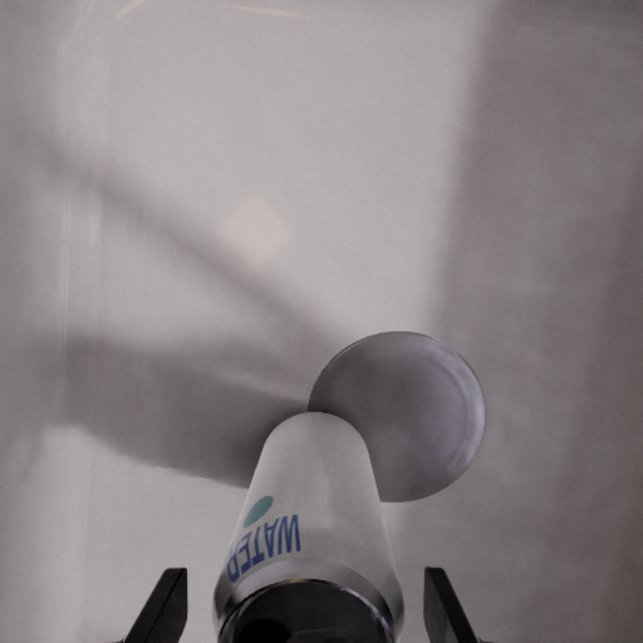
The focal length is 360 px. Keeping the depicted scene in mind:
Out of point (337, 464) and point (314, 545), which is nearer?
point (314, 545)

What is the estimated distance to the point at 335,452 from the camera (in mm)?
172

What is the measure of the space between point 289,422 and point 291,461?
4.8cm

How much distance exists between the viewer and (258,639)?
113 mm

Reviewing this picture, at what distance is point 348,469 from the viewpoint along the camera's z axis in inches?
6.40

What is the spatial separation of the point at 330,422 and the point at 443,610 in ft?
0.346

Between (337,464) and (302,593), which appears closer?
(302,593)

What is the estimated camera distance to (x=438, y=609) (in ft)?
0.373

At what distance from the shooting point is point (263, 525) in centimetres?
12.6

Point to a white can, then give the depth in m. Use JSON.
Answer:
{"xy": [324, 539], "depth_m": 0.117}

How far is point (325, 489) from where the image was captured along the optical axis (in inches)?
5.56

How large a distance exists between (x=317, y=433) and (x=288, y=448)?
18 mm

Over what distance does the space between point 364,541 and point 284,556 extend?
0.089 feet

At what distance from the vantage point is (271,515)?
0.129 meters

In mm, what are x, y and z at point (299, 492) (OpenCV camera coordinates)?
(-8, 65, 138)

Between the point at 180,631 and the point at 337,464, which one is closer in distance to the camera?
the point at 180,631

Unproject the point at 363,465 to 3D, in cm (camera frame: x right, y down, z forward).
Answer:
(2.1, 7.1, 17.9)

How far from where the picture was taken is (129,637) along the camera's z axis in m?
0.101
